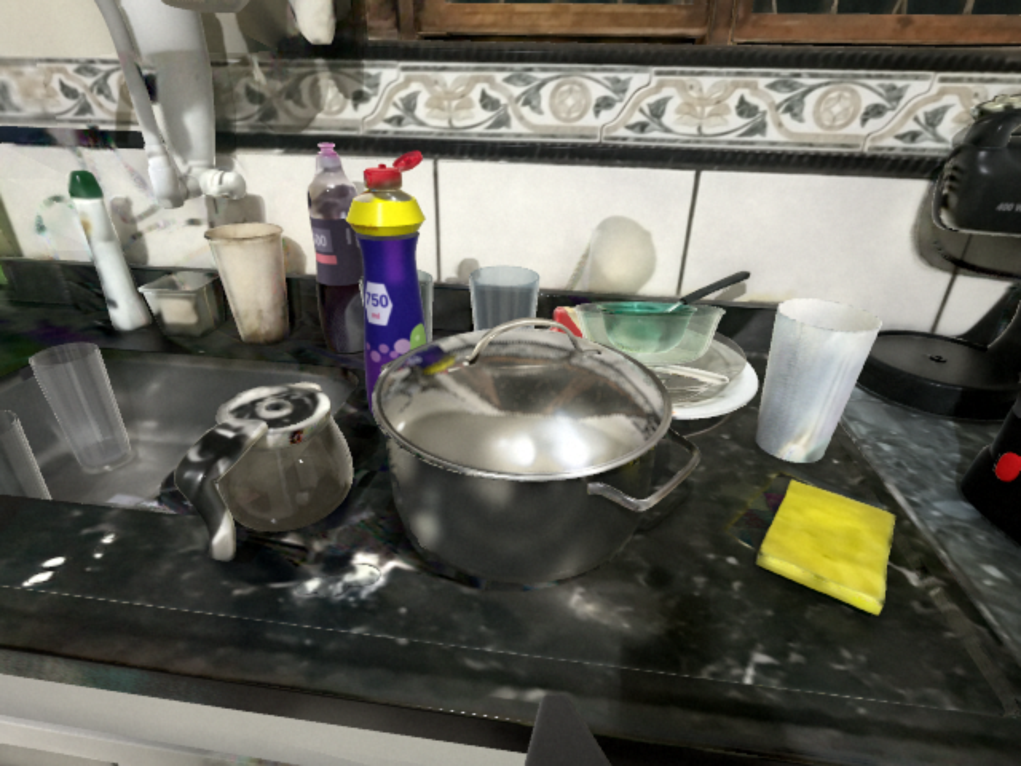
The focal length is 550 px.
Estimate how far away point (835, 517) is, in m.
0.45
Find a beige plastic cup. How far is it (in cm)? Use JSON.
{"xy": [254, 284], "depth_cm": 73.7}
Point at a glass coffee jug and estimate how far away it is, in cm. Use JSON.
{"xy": [272, 477], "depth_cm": 42.3}
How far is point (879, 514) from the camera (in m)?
0.46
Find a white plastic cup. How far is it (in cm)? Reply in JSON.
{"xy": [808, 398], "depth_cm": 51.3}
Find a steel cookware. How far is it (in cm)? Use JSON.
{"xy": [439, 394], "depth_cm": 38.2}
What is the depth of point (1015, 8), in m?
0.62
